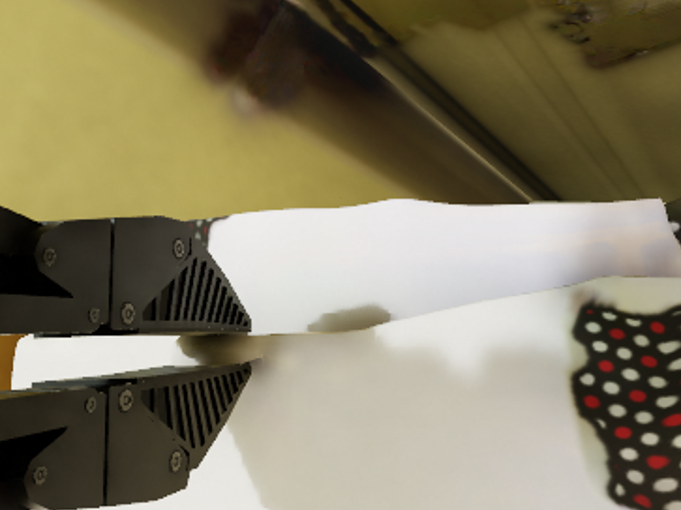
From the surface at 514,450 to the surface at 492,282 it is six centimetres.
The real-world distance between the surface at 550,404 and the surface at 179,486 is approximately ten centimetres.
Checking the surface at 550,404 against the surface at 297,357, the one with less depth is the surface at 550,404.
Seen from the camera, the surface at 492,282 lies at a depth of twenty-one centimetres.
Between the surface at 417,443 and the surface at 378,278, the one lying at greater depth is the surface at 378,278.
